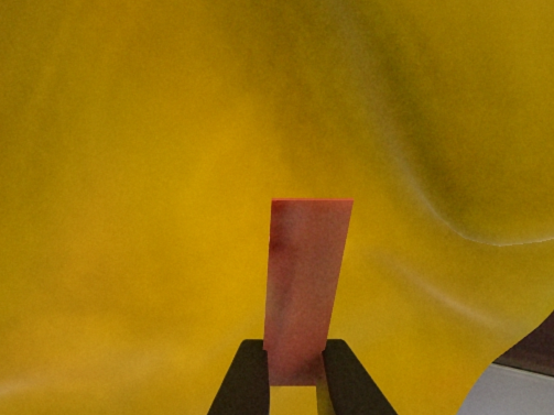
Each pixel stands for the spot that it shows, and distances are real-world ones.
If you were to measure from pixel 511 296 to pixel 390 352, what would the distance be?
0.271 ft

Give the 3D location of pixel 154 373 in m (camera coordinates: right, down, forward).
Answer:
(-0.034, 0.046, 0.194)

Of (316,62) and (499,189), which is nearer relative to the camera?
(499,189)

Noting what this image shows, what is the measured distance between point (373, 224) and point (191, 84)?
70 millimetres

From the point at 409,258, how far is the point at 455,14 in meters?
0.102

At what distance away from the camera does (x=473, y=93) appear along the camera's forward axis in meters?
0.119

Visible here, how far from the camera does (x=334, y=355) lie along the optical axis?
111 millimetres

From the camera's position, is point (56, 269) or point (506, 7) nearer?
point (506, 7)

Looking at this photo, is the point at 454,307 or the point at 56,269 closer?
the point at 56,269

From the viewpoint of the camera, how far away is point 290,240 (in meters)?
0.090

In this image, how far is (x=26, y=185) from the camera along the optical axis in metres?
0.131

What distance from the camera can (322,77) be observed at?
168 mm

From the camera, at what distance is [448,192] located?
0.132 metres

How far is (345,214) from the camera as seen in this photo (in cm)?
8.6

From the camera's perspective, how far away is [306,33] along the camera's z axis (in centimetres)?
16.0

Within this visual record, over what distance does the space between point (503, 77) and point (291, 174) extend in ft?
0.253

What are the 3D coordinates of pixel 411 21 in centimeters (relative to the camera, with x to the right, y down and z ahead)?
(2.2, -3.1, 11.8)
